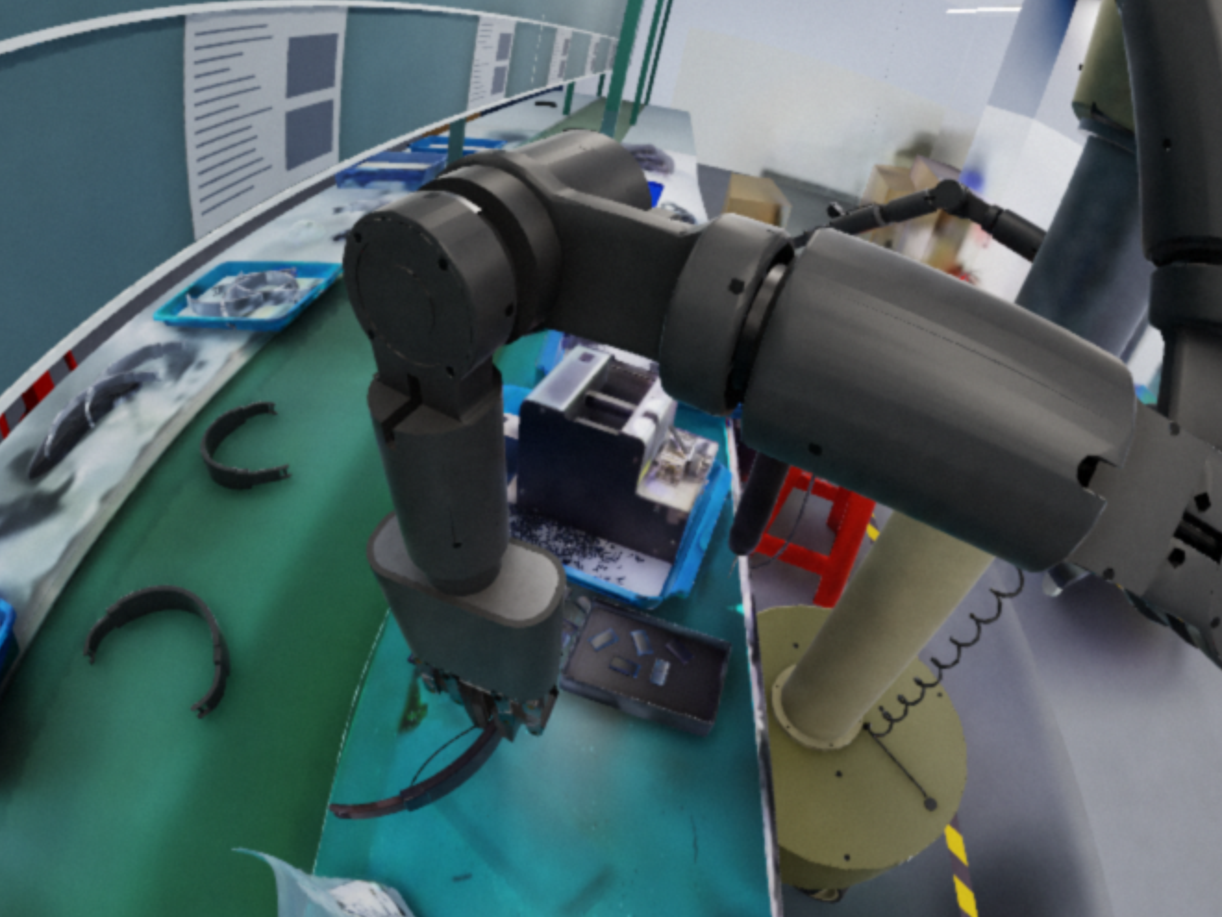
Prompt: Please estimate the real-world length of the dark grey tray seen at (584, 675), taking its longest visible dimension. Answer in inches.
Response: Measured along its longest side, the dark grey tray seen at (584, 675) is about 5.9 in.

Prompt: Estimate how far from the lens the dark grey tray seen at (584, 675) is. Answer in inches.
Response: The camera depth at the dark grey tray seen at (584, 675) is 21.6 in.

